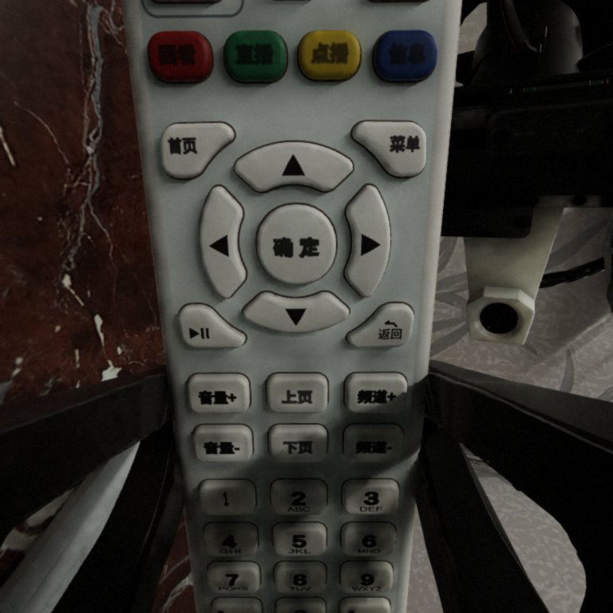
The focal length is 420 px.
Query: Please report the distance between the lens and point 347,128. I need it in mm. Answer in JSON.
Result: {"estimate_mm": 62}
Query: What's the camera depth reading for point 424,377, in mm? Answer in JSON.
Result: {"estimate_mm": 76}
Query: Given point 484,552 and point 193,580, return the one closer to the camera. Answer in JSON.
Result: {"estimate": "point 484,552"}
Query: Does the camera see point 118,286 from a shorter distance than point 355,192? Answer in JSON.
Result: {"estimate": false}
